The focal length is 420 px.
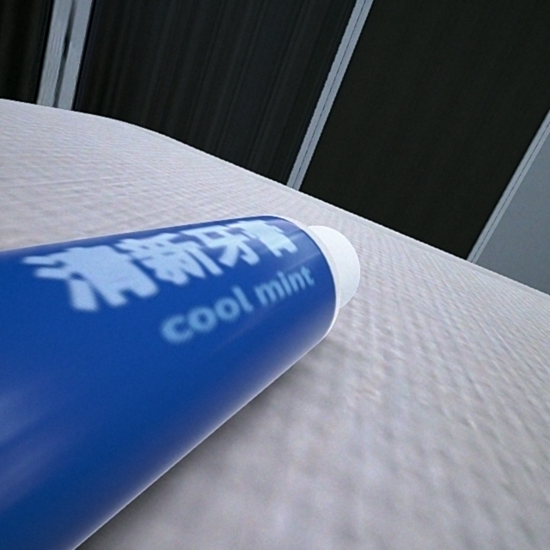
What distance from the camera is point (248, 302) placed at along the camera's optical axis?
0.07m

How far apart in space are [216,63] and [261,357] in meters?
0.89

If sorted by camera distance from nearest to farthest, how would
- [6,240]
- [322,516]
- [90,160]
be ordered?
[322,516] < [6,240] < [90,160]

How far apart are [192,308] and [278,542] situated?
0.04 meters

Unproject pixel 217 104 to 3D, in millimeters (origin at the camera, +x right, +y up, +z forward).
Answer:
(-120, 360, 883)

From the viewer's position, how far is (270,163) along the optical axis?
1030mm

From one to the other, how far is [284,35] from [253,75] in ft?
0.35

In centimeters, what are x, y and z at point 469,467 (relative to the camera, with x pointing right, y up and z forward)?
(4.7, -4.7, 10.1)

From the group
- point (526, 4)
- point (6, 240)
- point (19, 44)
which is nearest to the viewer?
point (6, 240)

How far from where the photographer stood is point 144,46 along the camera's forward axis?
29.70 inches

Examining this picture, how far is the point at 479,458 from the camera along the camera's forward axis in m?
0.11

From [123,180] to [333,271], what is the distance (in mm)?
173

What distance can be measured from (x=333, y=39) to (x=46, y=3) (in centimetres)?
59.5

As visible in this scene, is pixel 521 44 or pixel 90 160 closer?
pixel 90 160

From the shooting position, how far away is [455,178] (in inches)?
42.10

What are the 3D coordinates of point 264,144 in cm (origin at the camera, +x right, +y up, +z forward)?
(-2.5, 30.9, 99.4)

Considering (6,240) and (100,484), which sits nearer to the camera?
(100,484)

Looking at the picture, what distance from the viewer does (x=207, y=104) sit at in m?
0.87

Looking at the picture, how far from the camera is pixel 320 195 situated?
1.10 m

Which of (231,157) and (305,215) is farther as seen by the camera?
(231,157)

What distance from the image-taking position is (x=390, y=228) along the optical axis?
3.669ft

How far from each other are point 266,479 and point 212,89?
90.1cm

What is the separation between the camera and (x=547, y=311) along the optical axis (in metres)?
0.35
